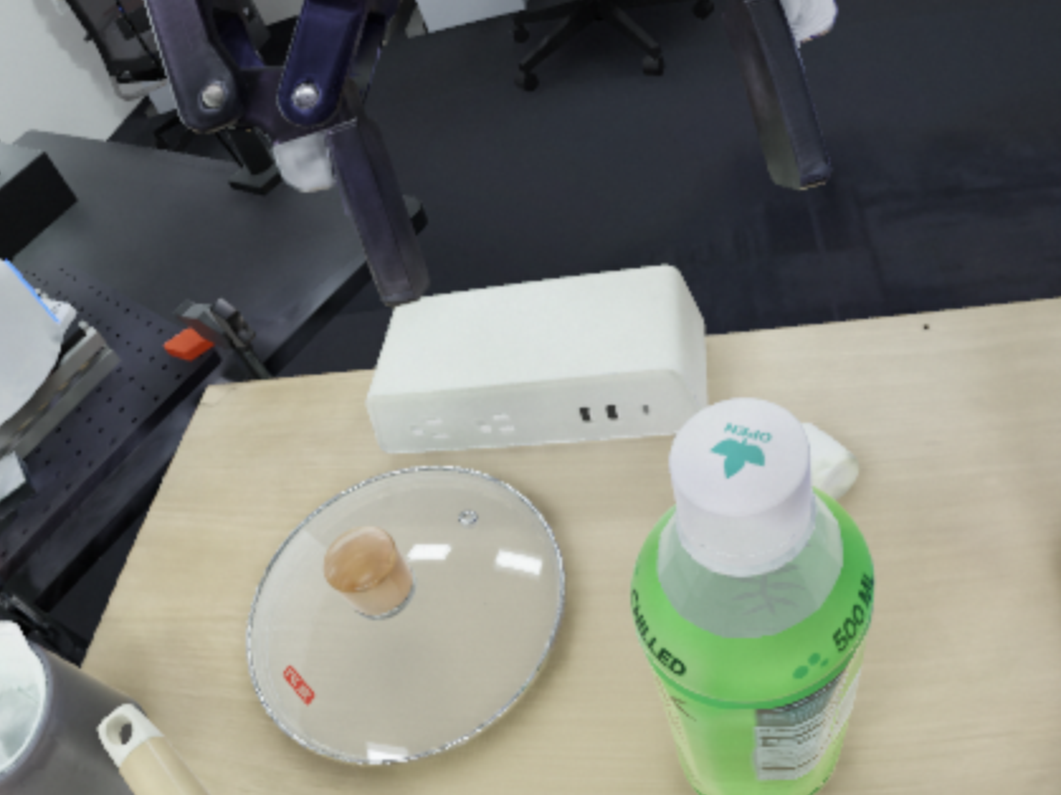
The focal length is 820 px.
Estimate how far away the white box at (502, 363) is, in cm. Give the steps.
True size ~ 17.9 cm
Opposite edges: (374, 374), (706, 346)
Apparent size = sqrt((706 - 374)**2 + (374 - 346)**2) = 333 px
Depth = focal length * true size / apparent size = 820 * 17.9 / 333 = 44.1 cm
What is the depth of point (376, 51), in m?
0.16
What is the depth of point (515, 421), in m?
0.43
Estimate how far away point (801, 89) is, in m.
0.14
